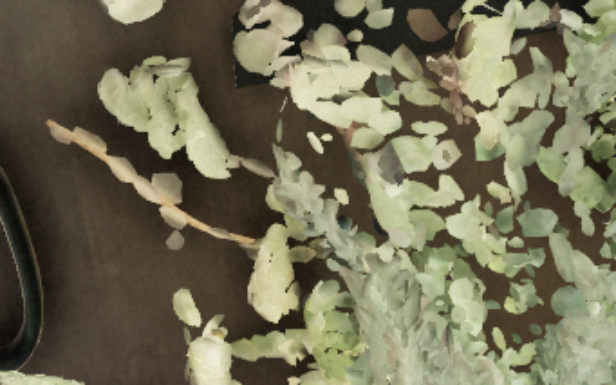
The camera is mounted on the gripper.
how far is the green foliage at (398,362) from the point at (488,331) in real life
About 18.2cm, straight-line.
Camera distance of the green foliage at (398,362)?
12.1cm, roughly.
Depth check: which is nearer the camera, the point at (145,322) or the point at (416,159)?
The point at (416,159) is closest.
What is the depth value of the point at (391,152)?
Its depth is about 16.9cm.
